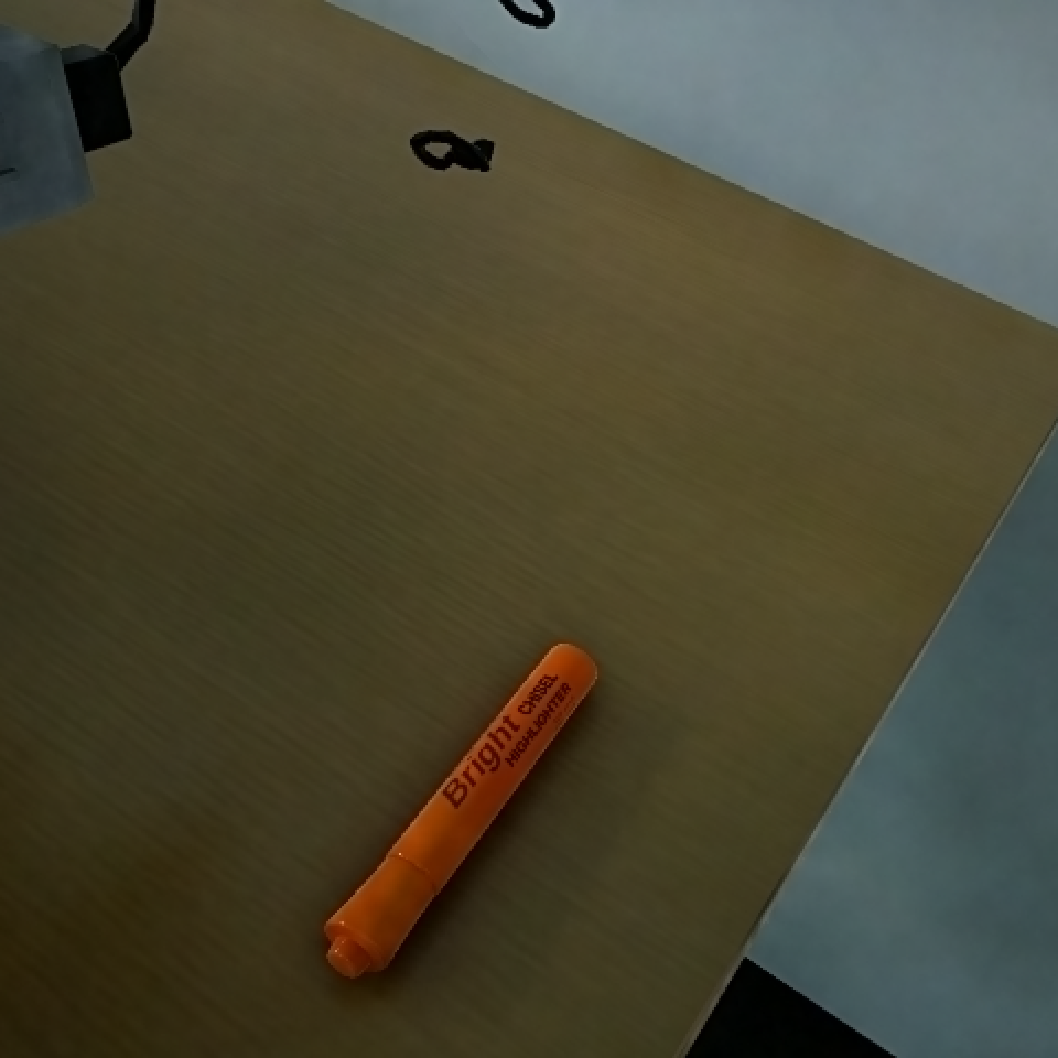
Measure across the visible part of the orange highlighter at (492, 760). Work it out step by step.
True size ≈ 1.7 cm
Edge pixels: (474, 746), (520, 782)
Apparent size = √((520 - 474)² + (782 - 746)²) = 58 px
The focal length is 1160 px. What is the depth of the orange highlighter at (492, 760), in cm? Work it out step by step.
Depth = focal length · true size / apparent size = 1160 · 1.7 / 58 = 34.0 cm
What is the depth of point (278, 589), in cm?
39.9
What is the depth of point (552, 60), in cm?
70.4
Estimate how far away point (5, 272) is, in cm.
49.8
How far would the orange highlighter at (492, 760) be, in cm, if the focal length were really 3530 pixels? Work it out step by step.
Depth = focal length · true size / apparent size = 3530 · 1.7 / 58 = 103.5 cm
